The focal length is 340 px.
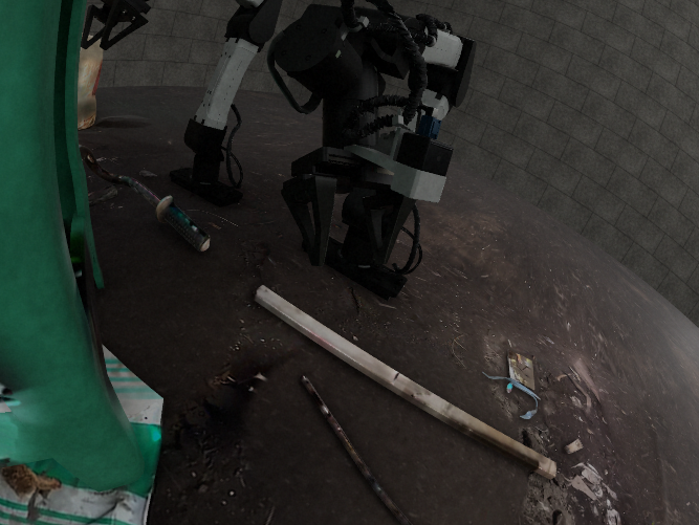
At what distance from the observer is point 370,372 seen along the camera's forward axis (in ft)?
1.342

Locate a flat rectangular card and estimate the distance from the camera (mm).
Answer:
(522, 370), 526 mm

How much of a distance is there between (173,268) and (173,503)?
1.094 ft

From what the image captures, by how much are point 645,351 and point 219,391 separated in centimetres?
126.9

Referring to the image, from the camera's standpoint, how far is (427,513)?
27.7 centimetres

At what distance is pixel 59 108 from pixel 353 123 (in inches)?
12.21

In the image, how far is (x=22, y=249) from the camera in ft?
0.302

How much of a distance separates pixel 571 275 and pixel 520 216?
59.3cm

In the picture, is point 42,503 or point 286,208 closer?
point 42,503

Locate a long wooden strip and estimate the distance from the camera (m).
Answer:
[364, 359], 0.420 m

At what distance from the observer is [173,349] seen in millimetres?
349

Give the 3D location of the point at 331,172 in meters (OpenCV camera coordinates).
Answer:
(-0.017, -0.087, 0.315)

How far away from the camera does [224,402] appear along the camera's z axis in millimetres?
321

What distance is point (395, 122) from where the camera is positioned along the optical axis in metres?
0.232

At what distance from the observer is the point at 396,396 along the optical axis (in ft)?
1.325

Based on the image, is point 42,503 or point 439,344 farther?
point 439,344

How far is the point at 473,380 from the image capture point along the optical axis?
1.542ft

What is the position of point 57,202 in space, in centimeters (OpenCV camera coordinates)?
(-15.6, -3.4, 12.9)

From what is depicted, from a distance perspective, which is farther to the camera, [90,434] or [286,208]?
[286,208]
